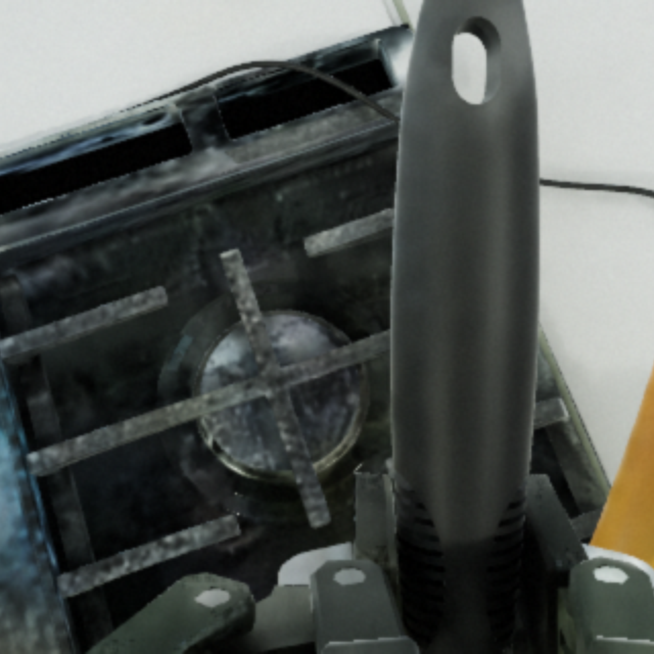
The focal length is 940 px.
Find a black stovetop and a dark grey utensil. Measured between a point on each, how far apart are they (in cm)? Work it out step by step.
Black stovetop: pixel (84, 583), depth ≈ 43.6 cm
Dark grey utensil: pixel (475, 152), depth ≈ 14.6 cm
Offset in the image plane ≈ 20.6 cm
Depth offset = 43.6 - 14.6 = 29.0 cm
Total distance = sqrt(offset in the image plane^2 + depth offset^2) = sqrt(20.6^2 + 29.0^2) = 35.6 cm
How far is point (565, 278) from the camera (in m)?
0.509
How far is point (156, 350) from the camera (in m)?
0.521
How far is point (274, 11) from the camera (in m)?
0.564
